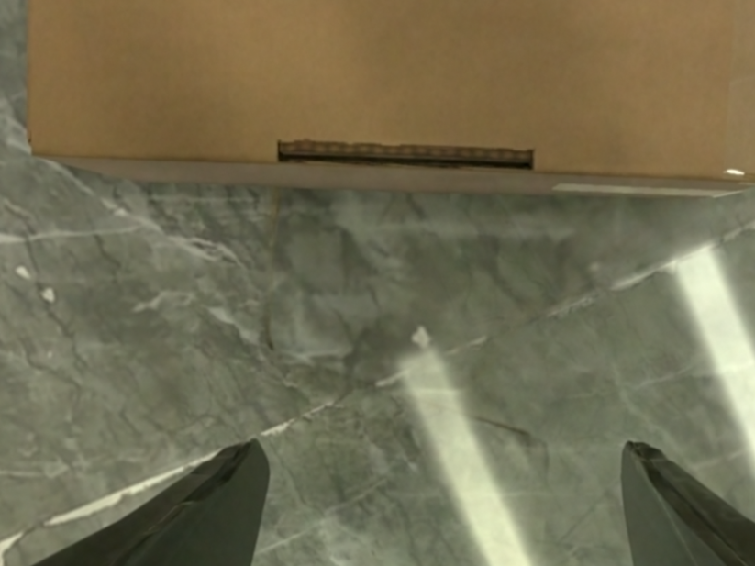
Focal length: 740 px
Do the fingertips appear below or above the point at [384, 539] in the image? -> Above.
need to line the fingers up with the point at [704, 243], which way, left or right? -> Right.
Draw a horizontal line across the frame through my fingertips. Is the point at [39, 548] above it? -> No.
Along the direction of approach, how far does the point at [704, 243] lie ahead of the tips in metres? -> 0.100 m.
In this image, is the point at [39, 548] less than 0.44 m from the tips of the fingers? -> Yes.
